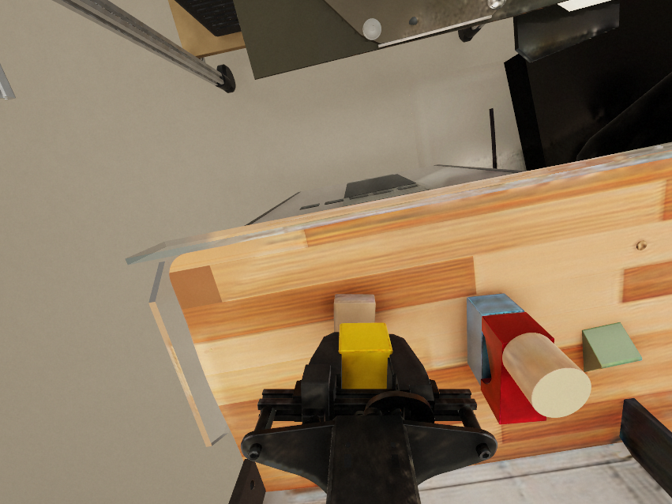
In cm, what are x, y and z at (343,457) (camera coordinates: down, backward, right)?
(7.1, -10.5, 0.3)

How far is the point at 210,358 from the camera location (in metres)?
0.251

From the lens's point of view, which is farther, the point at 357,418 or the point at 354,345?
the point at 354,345

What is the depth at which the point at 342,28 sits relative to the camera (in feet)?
0.509

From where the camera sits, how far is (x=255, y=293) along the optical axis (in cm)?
23.1

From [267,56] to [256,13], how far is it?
0.020 metres

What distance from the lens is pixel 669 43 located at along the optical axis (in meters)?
0.312

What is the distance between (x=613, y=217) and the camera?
198 mm

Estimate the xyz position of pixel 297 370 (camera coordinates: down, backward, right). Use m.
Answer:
(0.096, -0.250, -0.031)

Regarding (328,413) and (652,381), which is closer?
(328,413)

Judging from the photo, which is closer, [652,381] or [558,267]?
[558,267]

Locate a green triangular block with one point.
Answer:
(606, 342)

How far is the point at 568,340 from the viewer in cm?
22.9

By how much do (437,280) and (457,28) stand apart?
0.510 ft

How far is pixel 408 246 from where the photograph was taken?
0.699 feet

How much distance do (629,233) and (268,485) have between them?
14.46 inches

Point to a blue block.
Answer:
[500, 303]

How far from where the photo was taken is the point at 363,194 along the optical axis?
0.339 m

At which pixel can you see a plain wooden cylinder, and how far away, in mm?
[568, 392], 139 mm

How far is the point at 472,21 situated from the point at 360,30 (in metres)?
0.058
